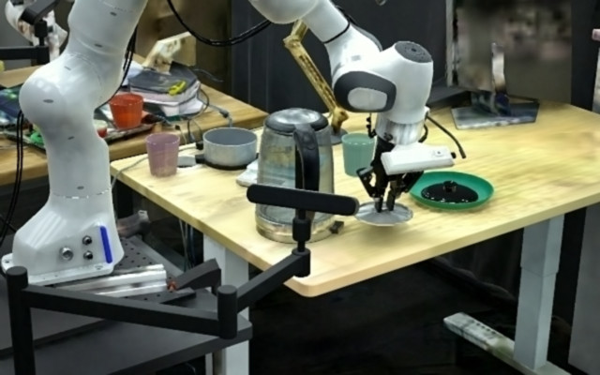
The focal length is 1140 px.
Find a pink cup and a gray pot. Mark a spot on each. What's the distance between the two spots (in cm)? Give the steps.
Pink cup: pixel (158, 151), depth ≈ 245.6 cm
Gray pot: pixel (243, 146), depth ≈ 251.7 cm
Offset in the image plane ≈ 18.0 cm
Depth offset = 251.7 - 245.6 = 6.1 cm
Total distance = sqrt(offset in the image plane^2 + depth offset^2) = sqrt(18.0^2 + 6.1^2) = 19.0 cm
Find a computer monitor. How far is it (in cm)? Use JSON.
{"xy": [502, 66], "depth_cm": 287.7}
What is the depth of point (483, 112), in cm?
292.2
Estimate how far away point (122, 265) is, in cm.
220.8
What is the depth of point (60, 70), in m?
1.926
